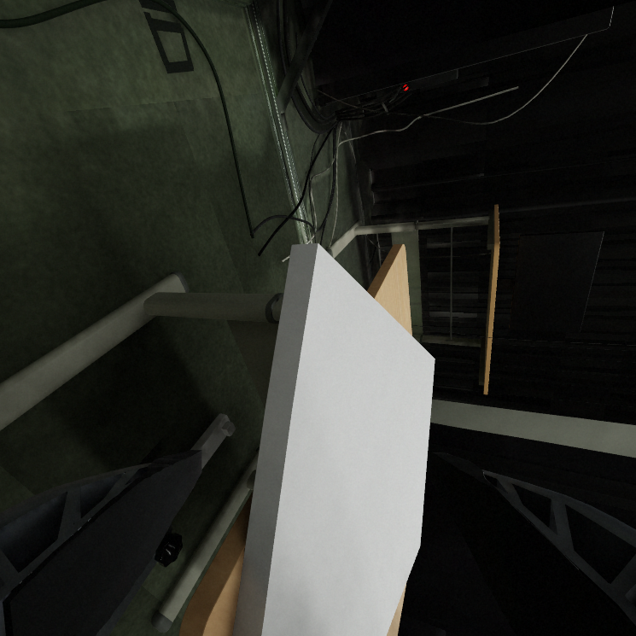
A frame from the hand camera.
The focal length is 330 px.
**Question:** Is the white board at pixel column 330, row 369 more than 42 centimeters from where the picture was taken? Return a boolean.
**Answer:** False

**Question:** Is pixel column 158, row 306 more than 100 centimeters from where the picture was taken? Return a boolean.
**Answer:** False

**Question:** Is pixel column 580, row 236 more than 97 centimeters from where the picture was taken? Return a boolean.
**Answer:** True

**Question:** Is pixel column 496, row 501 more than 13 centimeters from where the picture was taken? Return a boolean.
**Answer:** False

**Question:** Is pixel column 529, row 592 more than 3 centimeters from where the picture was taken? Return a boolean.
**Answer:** True

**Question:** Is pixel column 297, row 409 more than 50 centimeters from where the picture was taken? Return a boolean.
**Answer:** False

